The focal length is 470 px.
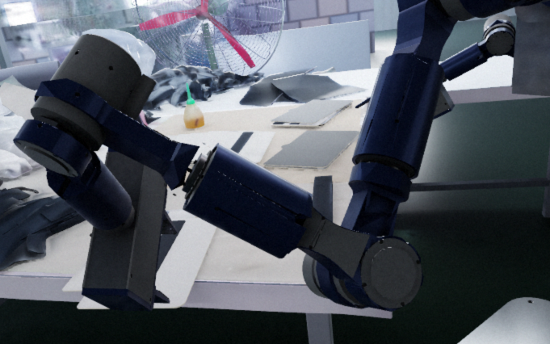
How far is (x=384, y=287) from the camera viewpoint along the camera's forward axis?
389mm

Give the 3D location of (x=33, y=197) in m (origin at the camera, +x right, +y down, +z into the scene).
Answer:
(-0.599, 0.063, 1.134)

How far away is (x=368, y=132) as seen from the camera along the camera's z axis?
0.47 m

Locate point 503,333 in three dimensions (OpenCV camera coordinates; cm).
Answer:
(53.4, 38.2, 112.1)

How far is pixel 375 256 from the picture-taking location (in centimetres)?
39.1

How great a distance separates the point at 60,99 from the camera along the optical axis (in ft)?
1.04

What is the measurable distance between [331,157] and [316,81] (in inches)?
35.58

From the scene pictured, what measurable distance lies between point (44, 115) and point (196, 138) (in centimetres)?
108.9

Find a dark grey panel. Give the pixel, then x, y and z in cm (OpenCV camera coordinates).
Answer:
(316, 113), at (12.7, -18.4, 152.3)

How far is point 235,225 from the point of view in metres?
0.36

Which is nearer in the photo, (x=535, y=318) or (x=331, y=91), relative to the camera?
(x=535, y=318)

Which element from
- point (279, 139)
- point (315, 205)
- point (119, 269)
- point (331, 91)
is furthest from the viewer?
point (331, 91)

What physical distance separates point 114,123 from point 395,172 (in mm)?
260

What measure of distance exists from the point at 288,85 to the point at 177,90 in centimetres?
50.1

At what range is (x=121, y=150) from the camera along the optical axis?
362 millimetres

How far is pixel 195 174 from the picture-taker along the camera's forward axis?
352 millimetres

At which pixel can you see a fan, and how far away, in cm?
[162,20], 231.8 cm

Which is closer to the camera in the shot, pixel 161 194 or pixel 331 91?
pixel 161 194

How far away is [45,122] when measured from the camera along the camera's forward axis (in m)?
0.31
